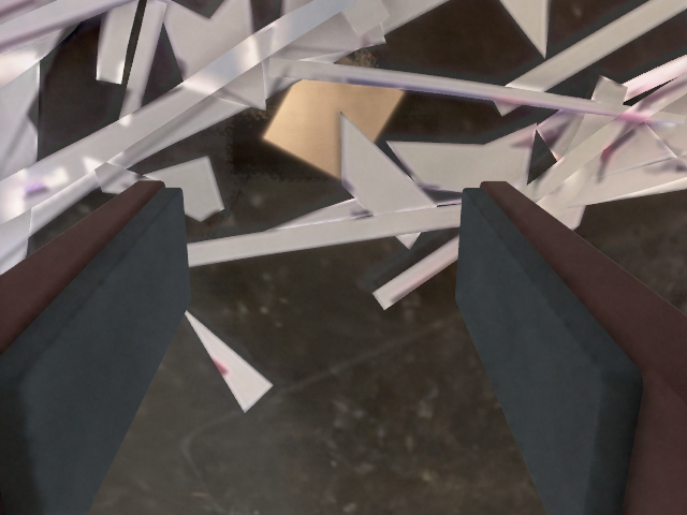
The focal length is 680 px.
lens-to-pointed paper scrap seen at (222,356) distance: 8.3in
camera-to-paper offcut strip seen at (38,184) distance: 7.6in
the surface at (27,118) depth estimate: 7.6in
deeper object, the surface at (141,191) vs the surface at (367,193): the surface at (367,193)
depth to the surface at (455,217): 7.9in
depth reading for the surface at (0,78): 7.5in
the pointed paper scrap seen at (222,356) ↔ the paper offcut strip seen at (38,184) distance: 2.9in
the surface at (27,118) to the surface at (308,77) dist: 3.2in
